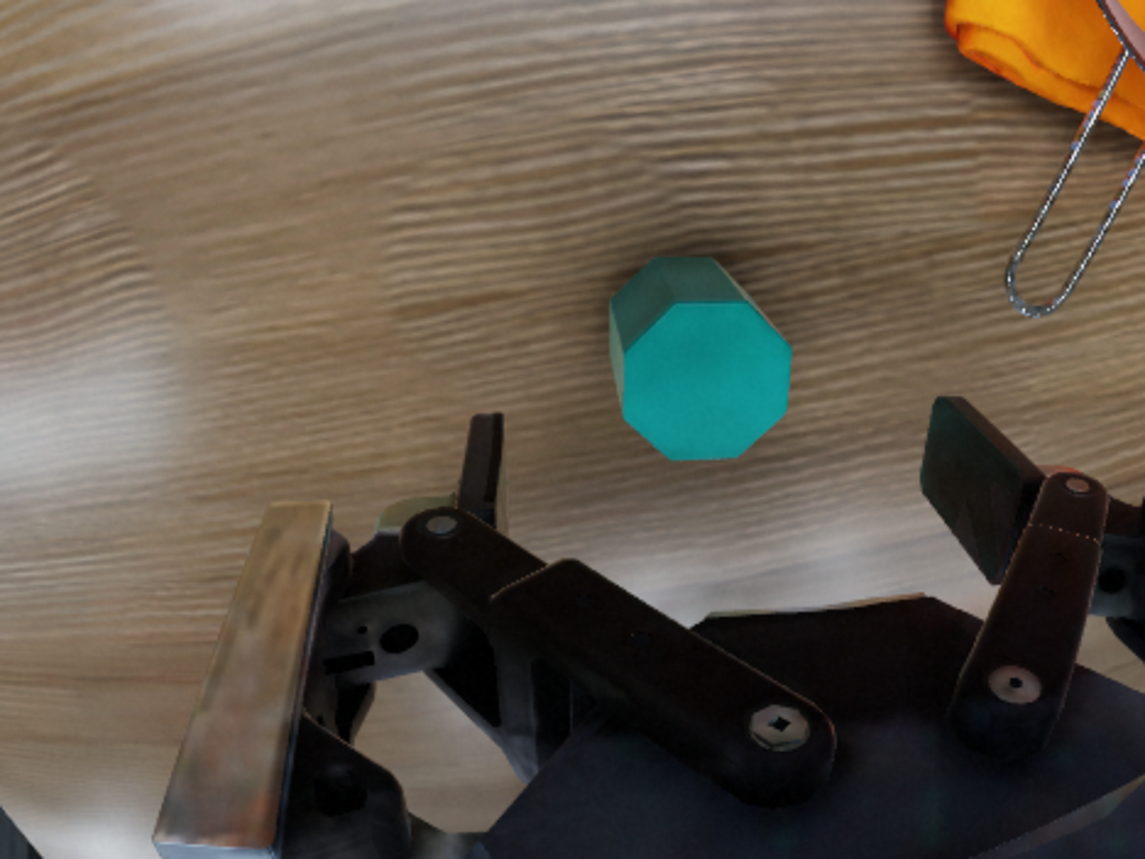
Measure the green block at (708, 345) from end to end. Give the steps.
True size ~ 3.8 cm
Endpoints: (629, 425), (753, 301)
Apparent size = sqrt((753 - 629)**2 + (425 - 301)**2) = 175 px
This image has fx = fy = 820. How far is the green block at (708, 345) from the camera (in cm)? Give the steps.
Distance from the camera = focal length * true size / apparent size = 820 * 3.8 / 175 = 17.8 cm
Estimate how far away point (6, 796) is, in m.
0.292
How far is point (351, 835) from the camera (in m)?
0.062
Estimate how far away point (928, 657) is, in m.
0.084
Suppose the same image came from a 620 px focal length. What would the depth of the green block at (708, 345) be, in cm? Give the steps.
Distance from the camera = focal length * true size / apparent size = 620 * 3.8 / 175 = 13.5 cm
